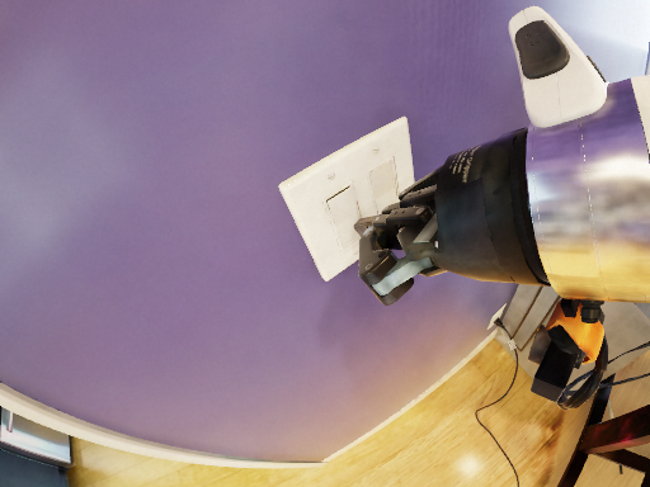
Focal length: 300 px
(1) So which is further, the light switch paddle at 344,225 or the white light switch at 296,190?
Solution: the light switch paddle
(2) More than 20 cm between the camera and the point at 358,230?
Solution: yes
(3) The point at 540,293 vs the point at 245,169: is the first one farther from the camera?
Solution: yes
(4) Which would the camera see as farther away: the point at 156,227 or the point at 362,192?
Solution: the point at 362,192
(5) If I drew a straight line from the point at 34,396 to the white light switch at 296,190, how long would it be? No need to be exact.
Solution: roughly 36 cm
